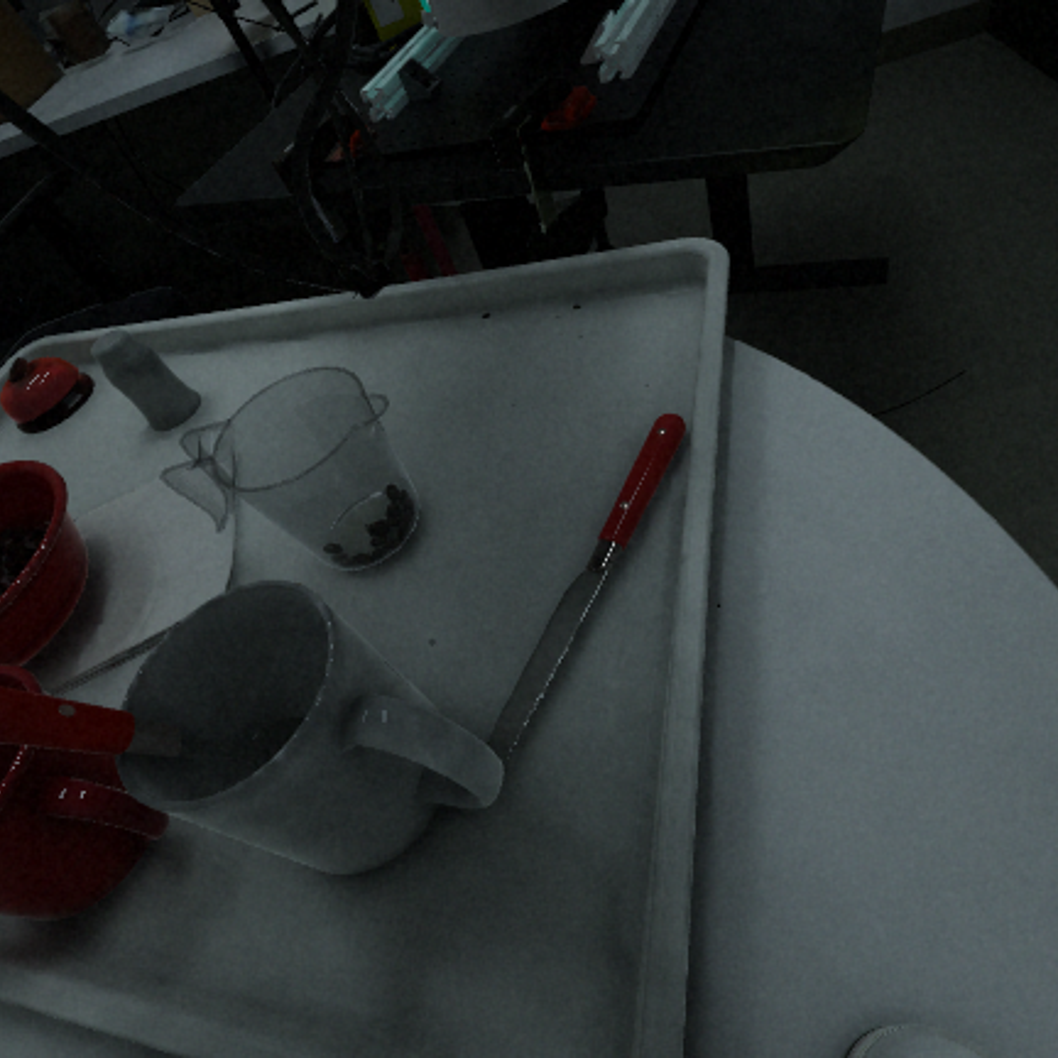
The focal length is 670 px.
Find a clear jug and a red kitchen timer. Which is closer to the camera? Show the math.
Clear jug: pixel (339, 498), depth ≈ 31.4 cm
Red kitchen timer: pixel (45, 383), depth ≈ 55.8 cm
Depths: 31.4 < 55.8
Answer: clear jug
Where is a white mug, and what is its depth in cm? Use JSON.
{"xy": [302, 804], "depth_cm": 21.6}
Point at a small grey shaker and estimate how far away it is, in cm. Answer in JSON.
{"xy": [145, 383], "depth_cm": 48.7}
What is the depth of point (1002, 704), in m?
0.247
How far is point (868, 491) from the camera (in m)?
0.317
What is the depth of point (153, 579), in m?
0.409
